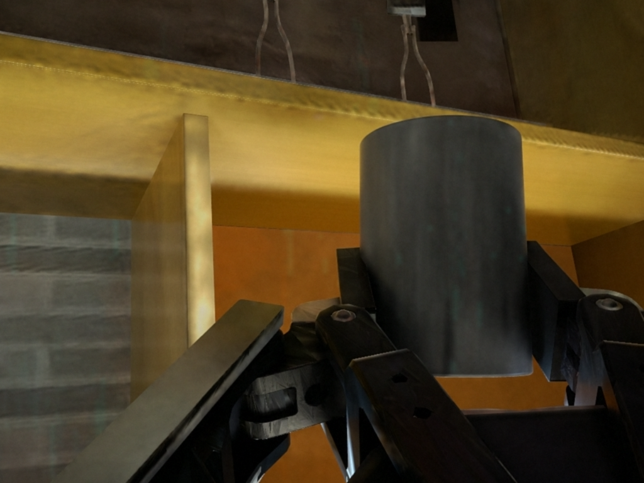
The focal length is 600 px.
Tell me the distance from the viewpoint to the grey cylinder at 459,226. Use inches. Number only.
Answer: 5.5
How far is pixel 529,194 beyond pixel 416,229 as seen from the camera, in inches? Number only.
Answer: 7.1
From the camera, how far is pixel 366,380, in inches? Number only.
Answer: 3.7
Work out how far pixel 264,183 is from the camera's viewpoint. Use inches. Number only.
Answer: 10.9
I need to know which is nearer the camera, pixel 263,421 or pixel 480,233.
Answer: pixel 263,421
